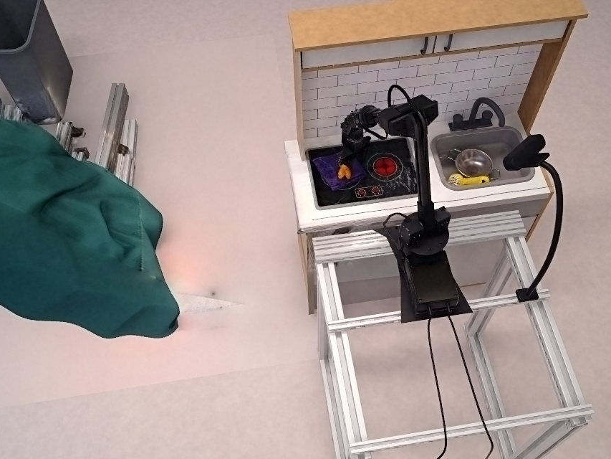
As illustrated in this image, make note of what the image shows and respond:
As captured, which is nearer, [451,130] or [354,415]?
[354,415]

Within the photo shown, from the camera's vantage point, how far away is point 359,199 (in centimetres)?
164.5

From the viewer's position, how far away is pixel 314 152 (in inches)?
67.88

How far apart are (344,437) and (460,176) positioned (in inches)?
30.85

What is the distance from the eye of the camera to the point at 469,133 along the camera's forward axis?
5.725 ft

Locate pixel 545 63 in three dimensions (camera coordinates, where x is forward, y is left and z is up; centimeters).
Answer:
(158.1, -57.7, 39.9)

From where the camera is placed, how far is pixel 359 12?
139.0cm

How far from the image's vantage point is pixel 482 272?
6.564 ft

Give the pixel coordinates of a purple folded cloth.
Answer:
(323,166)

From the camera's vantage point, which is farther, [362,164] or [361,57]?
[362,164]

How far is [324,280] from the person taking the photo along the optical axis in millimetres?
1500

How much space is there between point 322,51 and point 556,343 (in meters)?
0.801

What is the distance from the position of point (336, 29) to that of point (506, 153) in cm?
67.0

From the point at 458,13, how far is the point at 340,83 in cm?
33.3

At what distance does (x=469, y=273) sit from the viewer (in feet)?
6.532

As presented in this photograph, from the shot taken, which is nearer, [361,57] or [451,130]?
[361,57]

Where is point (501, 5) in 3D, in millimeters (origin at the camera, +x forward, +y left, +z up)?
(1394, -414, 474)

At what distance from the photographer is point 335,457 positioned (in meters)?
1.831

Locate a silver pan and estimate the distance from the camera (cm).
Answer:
[471, 158], 176.7 cm
